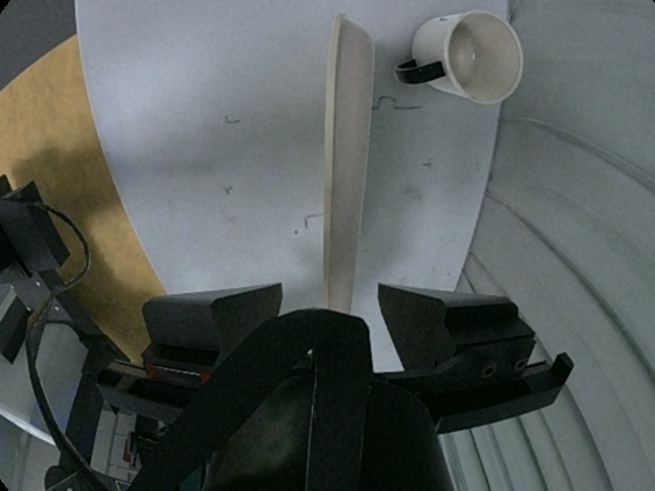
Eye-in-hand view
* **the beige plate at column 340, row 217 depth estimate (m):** 0.12
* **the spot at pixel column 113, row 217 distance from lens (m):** 0.35
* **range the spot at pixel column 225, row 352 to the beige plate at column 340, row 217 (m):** 0.07
